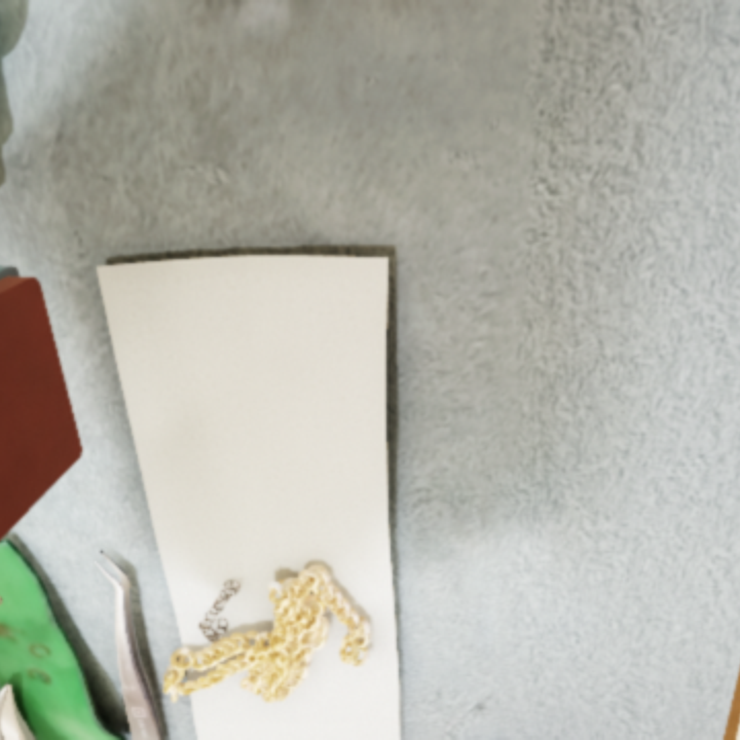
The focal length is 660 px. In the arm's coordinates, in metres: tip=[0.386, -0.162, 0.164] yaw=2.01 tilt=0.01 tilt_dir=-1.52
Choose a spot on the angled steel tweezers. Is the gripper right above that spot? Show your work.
Angled steel tweezers: at (140, 701)
Going straight down, the gripper lands at: (459, 213)
Gap right in the image ≈ -0.107 m
Gap up in the image ≈ -0.166 m
Image right, in the arm's axes = (cos(yaw), sin(yaw)) = (cos(2.01), sin(2.01)) = (-0.425, 0.905)
Image up, in the arm's axes = (-sin(yaw), cos(yaw)) = (-0.905, -0.425)
Move = gap right × image right + gap up × image up = -0.107 × (-0.425, 0.905) + (-0.166) × (-0.905, -0.425) = (0.196, -0.026) m
Target = tip + move = (0.386, -0.162) + (0.196, -0.026) = (0.582, -0.188) m
Distance to move = √(0.196² + (-0.026)²) = 0.198 m
Lined up (within 0.02 m)? 0.198 ≥ 0.02, so no
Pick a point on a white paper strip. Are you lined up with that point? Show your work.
White paper strip: at (274, 375)
Going straight down, the gripper lands at: (459, 213)
Gap right in the image ≈ -0.050 m
Gap up in the image ≈ -0.043 m
Image right, in the arm's axes = (cos(yaw), sin(yaw)) = (cos(2.01), sin(2.01)) = (-0.425, 0.905)
Image up, in the arm's axes = (-sin(yaw), cos(yaw)) = (-0.905, -0.425)
Move = gap right × image right + gap up × image up = -0.050 × (-0.425, 0.905) + (-0.043) × (-0.905, -0.425) = (0.060, -0.027) m
Target = tip + move = (0.386, -0.162) + (0.060, -0.027) = (0.446, -0.189) m
Distance to move = √(0.060² + (-0.027)²) = 0.066 m
Lined up (within 0.02 m)? 0.066 ≥ 0.02, so no
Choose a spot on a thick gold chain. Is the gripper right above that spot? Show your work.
Thick gold chain: at (303, 617)
Going straight down, the gripper lands at: (459, 213)
Gap right in the image ≈ -0.047 m
Gap up in the image ≈ -0.124 m
Image right, in the arm's axes = (cos(yaw), sin(yaw)) = (cos(2.01), sin(2.01)) = (-0.425, 0.905)
Image up, in the arm's axes = (-sin(yaw), cos(yaw)) = (-0.905, -0.425)
Move = gap right × image right + gap up × image up = -0.047 × (-0.425, 0.905) + (-0.124) × (-0.905, -0.425) = (0.132, 0.010) m
Target = tip + move = (0.386, -0.162) + (0.132, 0.010) = (0.518, -0.152) m
Distance to move = √(0.132² + 0.010²) = 0.132 m
Lined up (within 0.02 m)? 0.132 ≥ 0.02, so no
